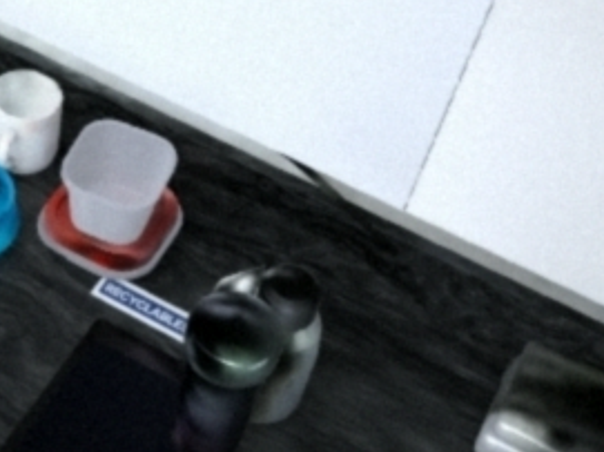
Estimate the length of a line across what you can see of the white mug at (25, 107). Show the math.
Real span: about 11.5 cm
Edge pixels: (25, 69), (25, 173)
Span in pixels = 173 - 69 = 104 px
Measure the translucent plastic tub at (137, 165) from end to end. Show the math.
Real span: about 11.9 cm
Edge pixels: (84, 231), (138, 128)
Span in pixels = sqrt((138 - 84)^2 + (231 - 128)^2) = 116 px
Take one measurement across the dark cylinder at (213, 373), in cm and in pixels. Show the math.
Real span: about 7.0 cm
Edge pixels: (185, 360), (258, 395)
Span in pixels = sqrt((258 - 185)^2 + (395 - 360)^2) = 81 px
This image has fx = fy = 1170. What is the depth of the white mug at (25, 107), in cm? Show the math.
Distance = focal length * real span / span in pixels = 1170 * 11.5 / 104 = 129.4 cm
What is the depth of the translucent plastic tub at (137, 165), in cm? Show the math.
Distance = focal length * real span / span in pixels = 1170 * 11.9 / 116 = 120.0 cm
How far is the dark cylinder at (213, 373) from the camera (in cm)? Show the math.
Distance = focal length * real span / span in pixels = 1170 * 7.0 / 81 = 101.1 cm
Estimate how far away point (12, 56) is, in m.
1.309
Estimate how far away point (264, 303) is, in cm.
100.8
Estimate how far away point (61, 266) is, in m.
1.241
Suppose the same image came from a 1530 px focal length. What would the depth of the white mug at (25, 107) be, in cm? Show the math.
Distance = focal length * real span / span in pixels = 1530 * 11.5 / 104 = 169.2 cm
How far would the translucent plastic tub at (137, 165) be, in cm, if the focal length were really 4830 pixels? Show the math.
Distance = focal length * real span / span in pixels = 4830 * 11.9 / 116 = 495.5 cm
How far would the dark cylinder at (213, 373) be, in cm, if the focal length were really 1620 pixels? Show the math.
Distance = focal length * real span / span in pixels = 1620 * 7.0 / 81 = 140.0 cm
